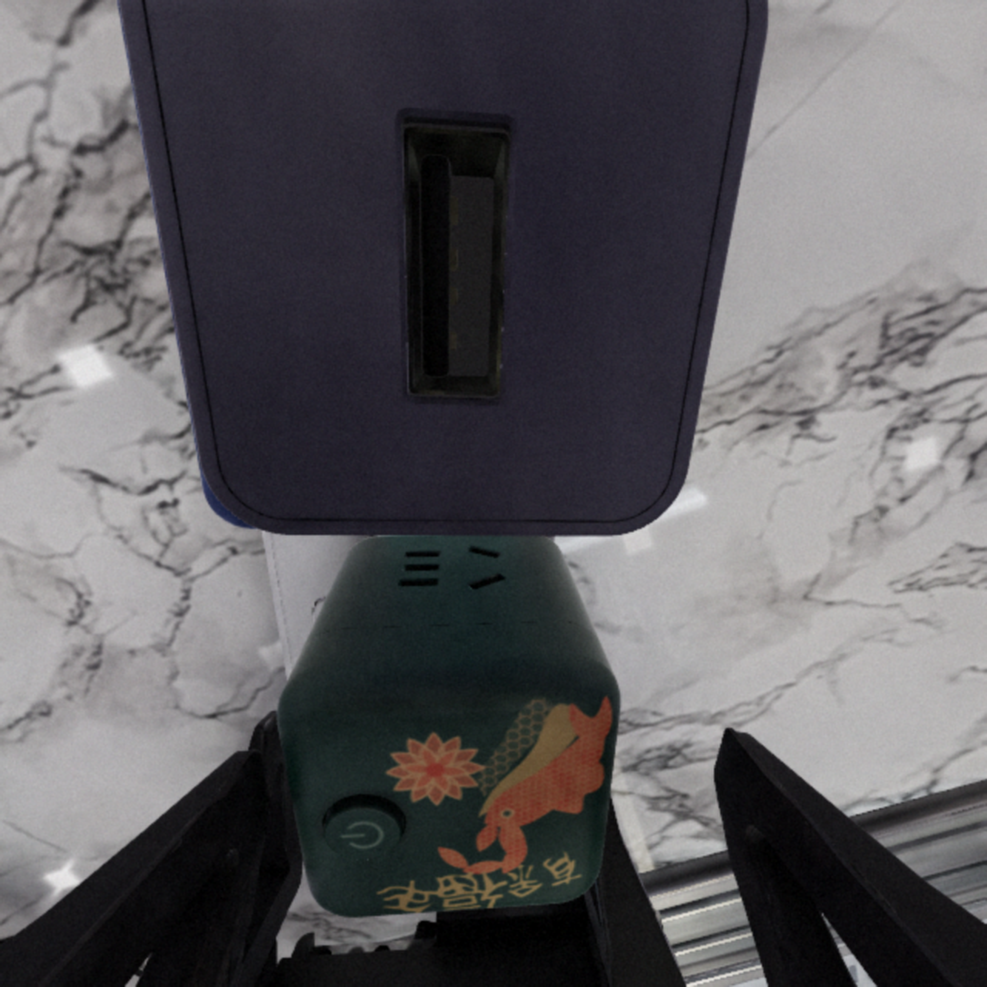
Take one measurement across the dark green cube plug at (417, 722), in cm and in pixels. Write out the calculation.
Physical size ≈ 5.4 cm
Edges: (279, 732), (619, 708)
Size in pixels = √((619 - 279)² + (732 - 708)²) = 341 px
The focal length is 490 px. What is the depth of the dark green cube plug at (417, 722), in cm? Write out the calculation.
Distance = focal length × physical size / size in pixels = 490 × 5.4 / 341 = 7.8 cm
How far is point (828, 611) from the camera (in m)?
0.183
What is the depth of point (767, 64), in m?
0.124
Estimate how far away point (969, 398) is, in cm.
15.7
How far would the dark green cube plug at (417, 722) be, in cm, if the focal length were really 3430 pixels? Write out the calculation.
Distance = focal length × physical size / size in pixels = 3430 × 5.4 / 341 = 54.3 cm
